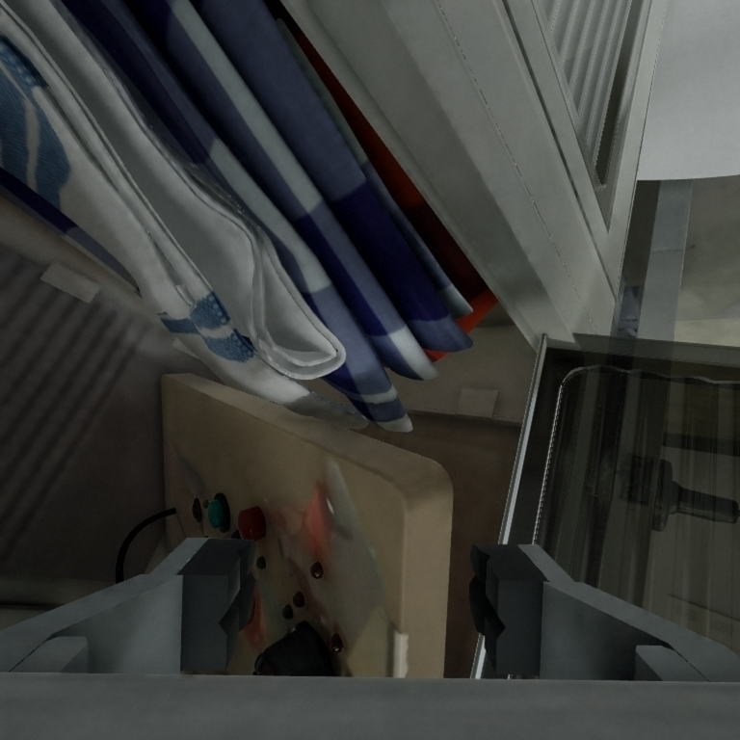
Please report the distance between the fingertips and the surface at column 69, row 544. Roughly is fine. Reply in plain English.
Looks like 0.28 metres.
Please report the left/right offset of the surface at column 471, row 498 from the gripper. Roughly is fine. Reply in plain English.
It's 0.05 metres to the right.
What's the left-right separation from the fingertips to the surface at column 432, row 212? Roughly is fine. Reply in plain English.
It's 0.02 metres to the right.
Given the wrist camera frame, should the end effector be moved up or down to point directly at the surface at column 432, row 212? Reply in plain English.
Move the hand up.
